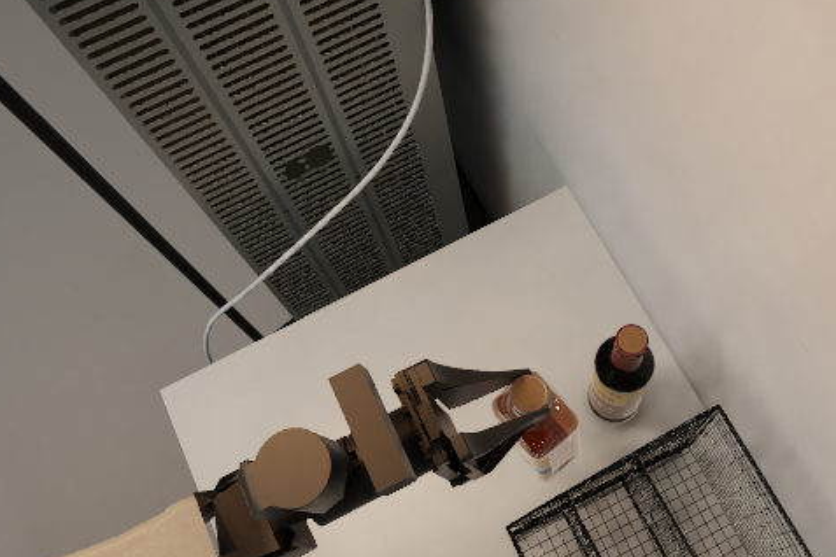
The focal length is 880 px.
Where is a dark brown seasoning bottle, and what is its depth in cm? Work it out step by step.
Pixel: (623, 377)
Endpoints: (592, 374), (644, 390)
Apparent size = sqrt((644 - 592)**2 + (390 - 374)**2) = 54 px
True size ~ 5.8 cm
Distance = focal length * true size / apparent size = 880 * 5.8 / 54 = 94.5 cm
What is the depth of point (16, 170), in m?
2.11
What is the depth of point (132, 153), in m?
2.10
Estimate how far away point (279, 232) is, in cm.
128.5
